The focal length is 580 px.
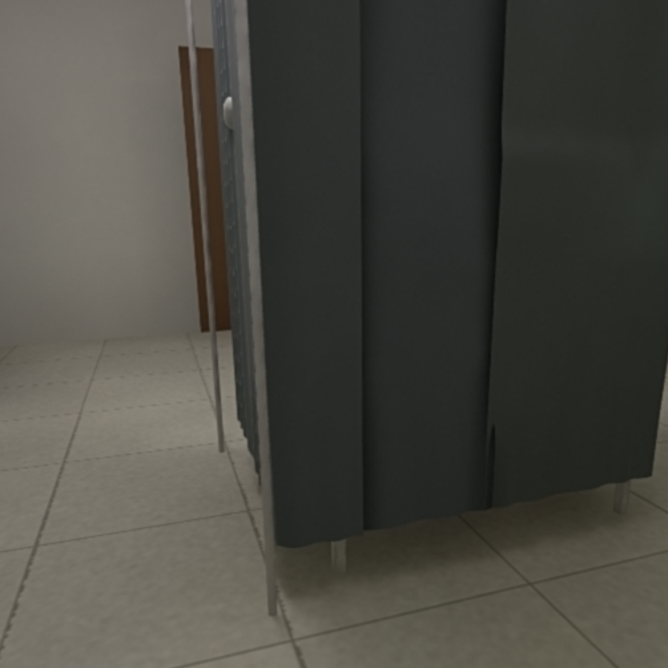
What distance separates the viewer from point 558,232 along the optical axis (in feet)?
4.53

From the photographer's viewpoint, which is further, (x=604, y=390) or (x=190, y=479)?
(x=190, y=479)

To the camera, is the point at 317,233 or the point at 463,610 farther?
the point at 463,610

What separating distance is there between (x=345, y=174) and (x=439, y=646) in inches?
39.49

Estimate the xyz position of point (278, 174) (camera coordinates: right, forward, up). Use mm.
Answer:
(-108, 1160, 310)

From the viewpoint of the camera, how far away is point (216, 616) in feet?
4.25

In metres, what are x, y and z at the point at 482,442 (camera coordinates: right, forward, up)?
(0.373, 1.435, -0.274)

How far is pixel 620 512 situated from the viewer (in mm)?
1699

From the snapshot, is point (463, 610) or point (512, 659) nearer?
point (512, 659)

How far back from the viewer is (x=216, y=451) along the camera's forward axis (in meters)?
2.24

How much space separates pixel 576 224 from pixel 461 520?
89.3 centimetres

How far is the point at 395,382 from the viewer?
133.2cm

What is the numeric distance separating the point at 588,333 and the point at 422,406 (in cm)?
48.6

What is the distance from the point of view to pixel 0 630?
127.0 centimetres

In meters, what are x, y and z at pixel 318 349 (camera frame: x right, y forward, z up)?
(-0.033, 1.247, -0.035)

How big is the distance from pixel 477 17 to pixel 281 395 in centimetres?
90.1

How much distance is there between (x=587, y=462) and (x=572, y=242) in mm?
600

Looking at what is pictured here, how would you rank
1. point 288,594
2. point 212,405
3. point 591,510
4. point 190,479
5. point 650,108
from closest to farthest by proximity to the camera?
1. point 288,594
2. point 650,108
3. point 591,510
4. point 190,479
5. point 212,405

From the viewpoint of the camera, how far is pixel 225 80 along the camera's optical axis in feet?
5.54

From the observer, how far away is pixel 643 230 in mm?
1479

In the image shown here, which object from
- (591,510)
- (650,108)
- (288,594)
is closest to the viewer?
(288,594)

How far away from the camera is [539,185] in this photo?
4.391 ft

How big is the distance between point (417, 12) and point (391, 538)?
1290 mm
